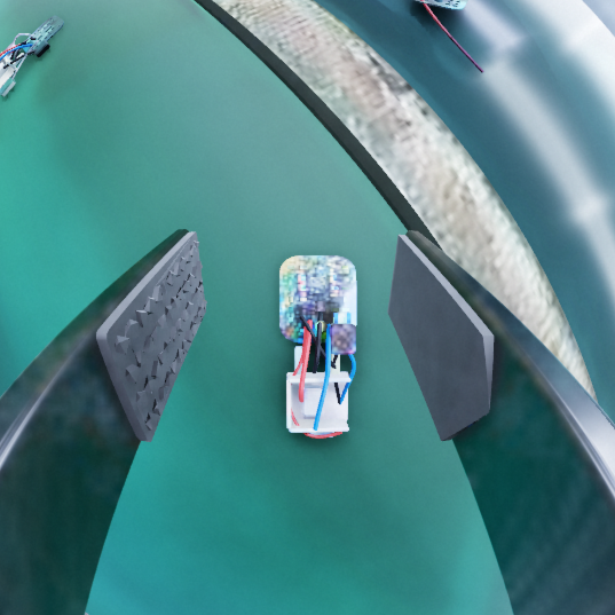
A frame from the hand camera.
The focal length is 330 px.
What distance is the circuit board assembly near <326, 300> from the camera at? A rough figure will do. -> 16 cm.
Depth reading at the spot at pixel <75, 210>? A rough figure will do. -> Looks like 15 cm.
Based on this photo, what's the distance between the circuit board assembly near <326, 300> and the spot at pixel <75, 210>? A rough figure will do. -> Close to 16 cm.
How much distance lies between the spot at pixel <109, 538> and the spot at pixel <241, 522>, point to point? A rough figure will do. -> Roughly 10 cm in a straight line.
